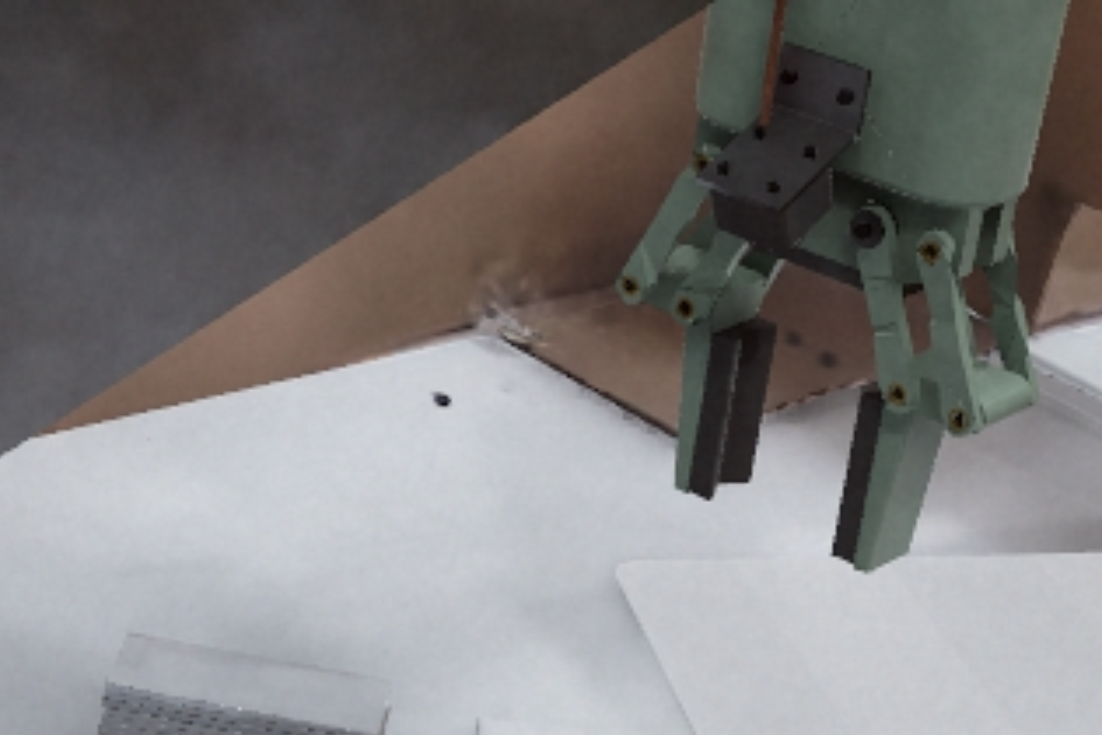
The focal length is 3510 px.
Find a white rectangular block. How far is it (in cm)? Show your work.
Position in the image: (148, 663)
Endpoints: (115, 660), (384, 710)
Span in the image = sqrt((384 - 115)^2 + (710 - 660)^2) = 274 px
Physical span ≈ 8.3 cm
Distance from the camera = focal length * physical span / span in the image = 3510 * 8.3 / 274 = 106.3 cm
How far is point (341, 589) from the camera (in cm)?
119.4
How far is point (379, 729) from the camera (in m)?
1.041
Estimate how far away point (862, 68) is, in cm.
91.0
